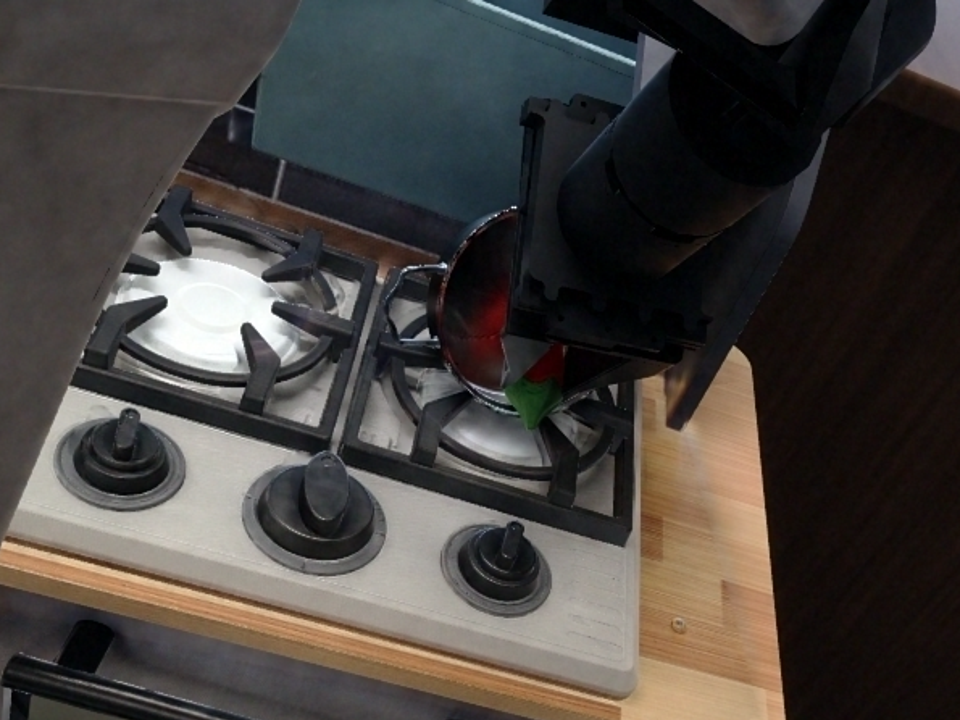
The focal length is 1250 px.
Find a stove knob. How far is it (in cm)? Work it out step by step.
Location: (144, 460)
Endpoints: (84, 479), (159, 437)
Apparent size = sqrt((159 - 84)^2 + (479 - 437)^2) = 86 px
Actual size: about 3.3 cm
Depth = focal length * actual size / apparent size = 1250 * 3.3 / 86 = 48.0 cm
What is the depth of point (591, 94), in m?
0.581
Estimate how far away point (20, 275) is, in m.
0.164
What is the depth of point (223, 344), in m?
0.556
